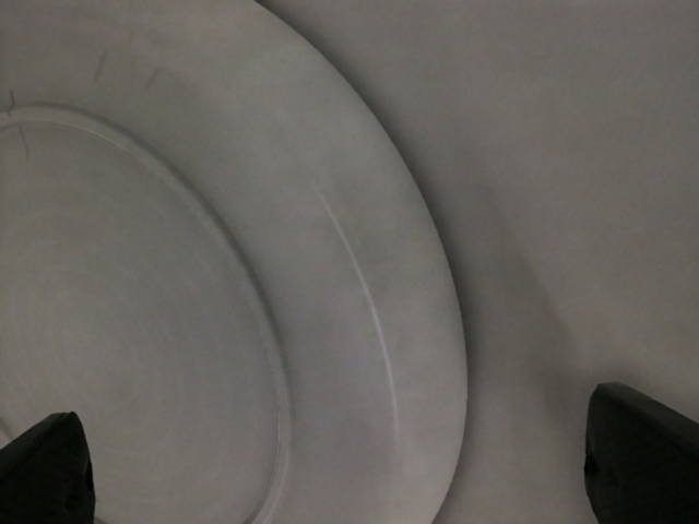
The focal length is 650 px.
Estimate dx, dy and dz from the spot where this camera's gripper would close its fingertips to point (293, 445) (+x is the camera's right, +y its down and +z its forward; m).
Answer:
(-0.011, 0.007, 0.022)

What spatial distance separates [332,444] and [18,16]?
4.48 inches

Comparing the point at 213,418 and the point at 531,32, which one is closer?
the point at 531,32

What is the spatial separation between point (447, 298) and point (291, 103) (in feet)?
0.162

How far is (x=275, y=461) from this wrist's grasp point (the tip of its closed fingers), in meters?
0.033

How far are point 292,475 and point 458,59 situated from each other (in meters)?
0.094

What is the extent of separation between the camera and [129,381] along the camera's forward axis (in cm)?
16.1

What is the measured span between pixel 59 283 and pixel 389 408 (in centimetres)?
9.1

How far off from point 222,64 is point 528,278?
0.071m

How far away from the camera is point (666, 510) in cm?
9.2

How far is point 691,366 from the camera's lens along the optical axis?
0.381ft

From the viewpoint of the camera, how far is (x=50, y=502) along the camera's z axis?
99 millimetres

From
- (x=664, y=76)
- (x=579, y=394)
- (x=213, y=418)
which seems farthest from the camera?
(x=213, y=418)

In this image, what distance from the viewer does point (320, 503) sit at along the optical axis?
0.464 feet

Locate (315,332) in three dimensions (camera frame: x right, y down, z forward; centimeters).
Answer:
(-0.7, 1.4, 12.7)

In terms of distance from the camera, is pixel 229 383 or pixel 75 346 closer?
pixel 229 383

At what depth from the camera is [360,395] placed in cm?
12.6

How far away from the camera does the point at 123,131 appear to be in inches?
5.26

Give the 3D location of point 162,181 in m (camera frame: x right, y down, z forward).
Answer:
(-0.039, -0.017, 0.134)

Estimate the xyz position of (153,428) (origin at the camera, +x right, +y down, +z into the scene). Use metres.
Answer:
(-0.049, 0.042, 0.162)

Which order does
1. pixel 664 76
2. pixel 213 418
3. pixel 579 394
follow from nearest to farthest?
pixel 664 76
pixel 579 394
pixel 213 418

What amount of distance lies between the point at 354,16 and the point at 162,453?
0.114 m

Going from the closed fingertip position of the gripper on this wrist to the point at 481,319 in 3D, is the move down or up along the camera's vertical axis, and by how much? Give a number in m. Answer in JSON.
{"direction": "up", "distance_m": 0.021}

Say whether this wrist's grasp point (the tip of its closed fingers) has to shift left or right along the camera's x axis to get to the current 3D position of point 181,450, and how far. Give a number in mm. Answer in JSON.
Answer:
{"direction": "left", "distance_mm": 40}

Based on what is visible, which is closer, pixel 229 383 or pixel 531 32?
pixel 531 32

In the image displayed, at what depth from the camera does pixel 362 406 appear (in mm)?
127

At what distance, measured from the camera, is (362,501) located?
13.5 centimetres
